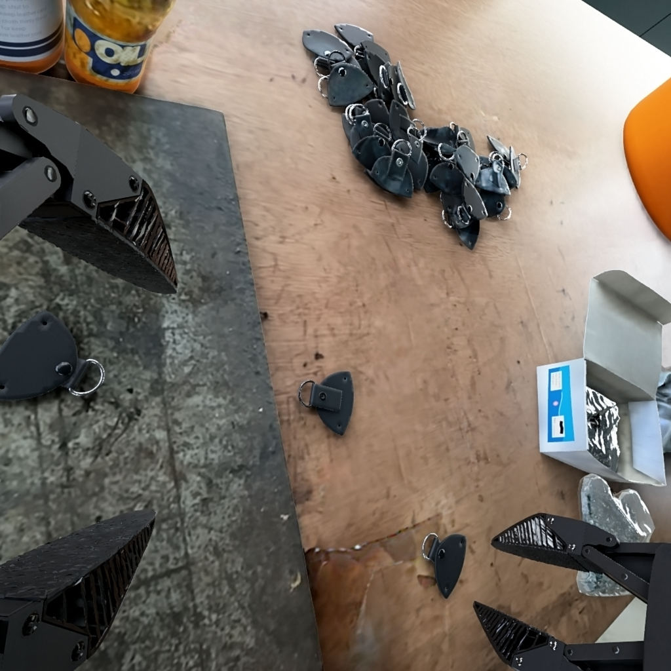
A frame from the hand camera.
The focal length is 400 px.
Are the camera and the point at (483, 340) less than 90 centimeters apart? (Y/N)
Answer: Y
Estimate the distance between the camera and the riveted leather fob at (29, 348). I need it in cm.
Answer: Close to 22.0 centimeters.
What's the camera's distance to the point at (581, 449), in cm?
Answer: I'd say 39.9 centimeters.
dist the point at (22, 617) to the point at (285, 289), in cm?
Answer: Approximately 25.9 centimeters.
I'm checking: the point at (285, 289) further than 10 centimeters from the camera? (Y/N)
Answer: Y
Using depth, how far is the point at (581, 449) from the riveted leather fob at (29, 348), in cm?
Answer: They're about 46.2 centimeters apart.
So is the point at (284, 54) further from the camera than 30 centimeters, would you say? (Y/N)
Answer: Y
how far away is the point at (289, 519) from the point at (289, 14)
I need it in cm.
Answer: I get 46.7 centimeters.
